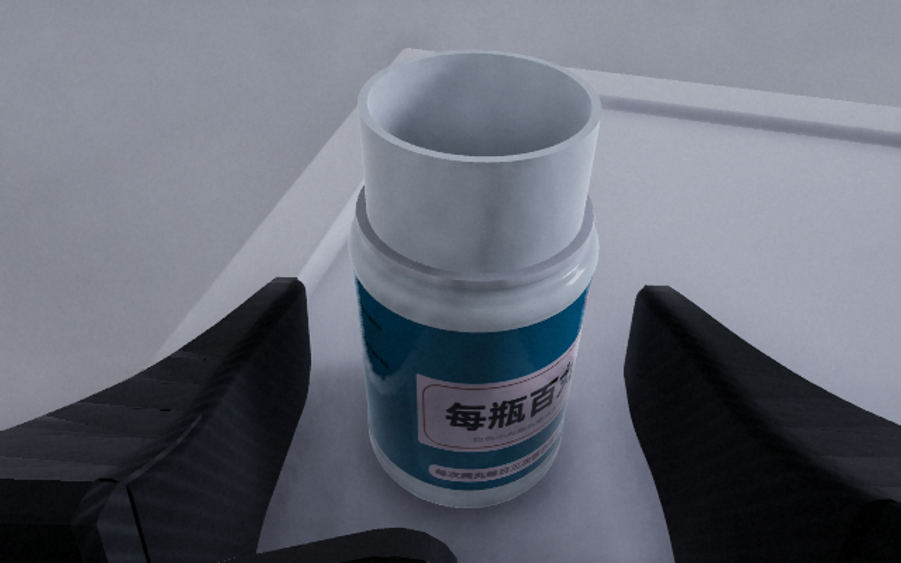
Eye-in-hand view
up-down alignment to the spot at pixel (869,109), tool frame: up: 0.8 centimeters
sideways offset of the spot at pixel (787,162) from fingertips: right: 9.9 centimeters
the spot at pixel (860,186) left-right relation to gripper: right
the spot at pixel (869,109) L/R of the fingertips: right
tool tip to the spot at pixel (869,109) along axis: 12.2 centimeters
